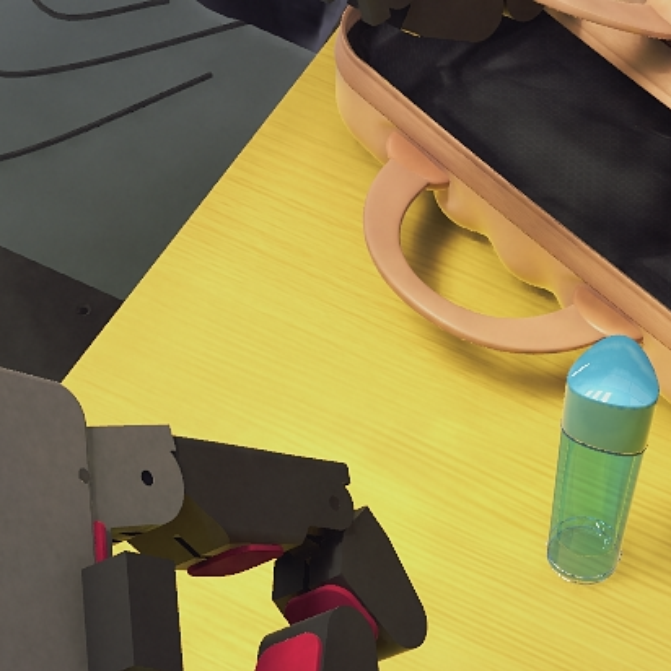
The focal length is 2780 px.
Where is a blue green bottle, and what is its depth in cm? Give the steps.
Location: (587, 536)
Edges: (552, 497), (628, 514)
Apparent size = √((628 − 552)² + (514 − 497)²) = 78 px
Actual size ≈ 3.5 cm
Distance from the camera = focal length × actual size / apparent size = 2780 × 3.5 / 78 = 124.7 cm
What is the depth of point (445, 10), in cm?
119.9
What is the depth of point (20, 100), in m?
2.494
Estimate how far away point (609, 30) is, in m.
1.250
